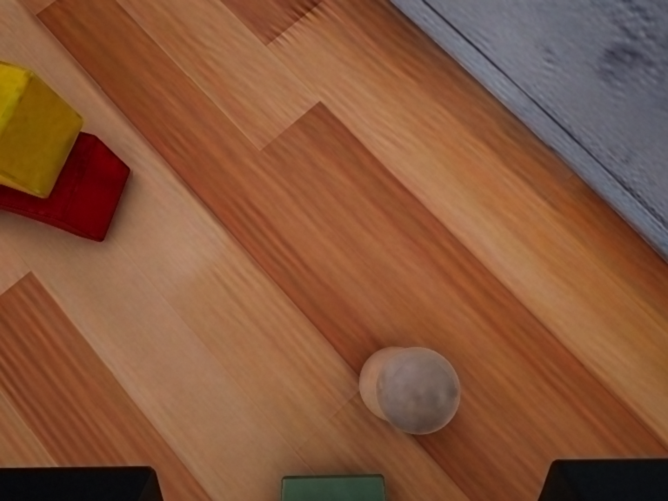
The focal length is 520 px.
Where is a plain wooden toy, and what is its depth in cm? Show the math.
Location: (386, 378)
Opposite edges: (408, 432), (411, 347)
Size in pixels = sqrt((411 - 408)**2 + (432 - 347)**2) = 85 px
True size ~ 2.0 cm
Distance = focal length * true size / size in pixels = 520 * 2.0 / 85 = 12.2 cm
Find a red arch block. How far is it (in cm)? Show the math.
Location: (95, 186)
Opposite edges: (48, 225), (81, 131)
Size in pixels = sqrt((81 - 48)**2 + (225 - 131)**2) = 100 px
True size ~ 3.2 cm
Distance = focal length * true size / size in pixels = 520 * 3.2 / 100 = 16.6 cm
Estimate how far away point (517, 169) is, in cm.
19.2
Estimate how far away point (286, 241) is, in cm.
18.7
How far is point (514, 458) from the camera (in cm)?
17.0
